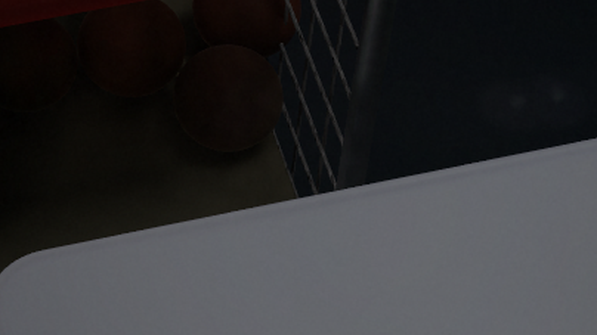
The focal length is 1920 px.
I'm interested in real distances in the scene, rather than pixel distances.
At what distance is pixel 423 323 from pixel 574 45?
119.8 centimetres

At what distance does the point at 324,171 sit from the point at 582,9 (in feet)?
1.232

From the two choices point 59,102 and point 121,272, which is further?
point 59,102

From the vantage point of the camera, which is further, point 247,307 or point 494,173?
point 494,173

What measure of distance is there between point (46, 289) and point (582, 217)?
0.265 meters

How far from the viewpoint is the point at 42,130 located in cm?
136.6

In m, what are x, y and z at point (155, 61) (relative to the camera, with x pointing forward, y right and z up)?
(1.346, -0.100, 0.074)

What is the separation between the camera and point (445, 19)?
2.066 metres

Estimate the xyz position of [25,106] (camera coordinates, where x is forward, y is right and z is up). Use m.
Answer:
(1.342, -0.190, 0.042)

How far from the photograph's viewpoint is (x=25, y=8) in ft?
3.422

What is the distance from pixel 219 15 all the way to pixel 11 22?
0.343 m

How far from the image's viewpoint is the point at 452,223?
3.087 feet

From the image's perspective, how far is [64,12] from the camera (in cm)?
105.2

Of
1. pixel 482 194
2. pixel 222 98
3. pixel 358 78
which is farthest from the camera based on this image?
pixel 222 98

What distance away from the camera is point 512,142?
6.456 feet

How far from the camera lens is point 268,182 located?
4.442 feet

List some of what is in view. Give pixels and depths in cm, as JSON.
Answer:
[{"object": "reddish-brown ball", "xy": [213, 108], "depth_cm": 131.6}]

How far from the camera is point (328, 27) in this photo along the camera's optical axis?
2046 mm
